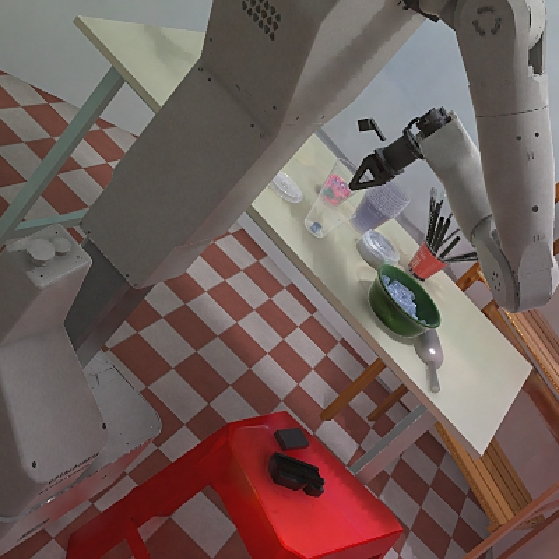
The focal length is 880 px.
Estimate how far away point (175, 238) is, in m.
1.500
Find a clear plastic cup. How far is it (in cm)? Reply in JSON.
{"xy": [330, 208], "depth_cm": 181.5}
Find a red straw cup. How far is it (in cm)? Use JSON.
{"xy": [428, 264], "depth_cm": 207.2}
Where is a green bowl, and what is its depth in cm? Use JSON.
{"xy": [393, 319], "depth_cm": 176.6}
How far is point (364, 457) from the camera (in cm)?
235.5
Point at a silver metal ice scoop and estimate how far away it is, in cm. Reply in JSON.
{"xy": [429, 345], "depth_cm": 181.1}
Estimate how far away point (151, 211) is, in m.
1.505
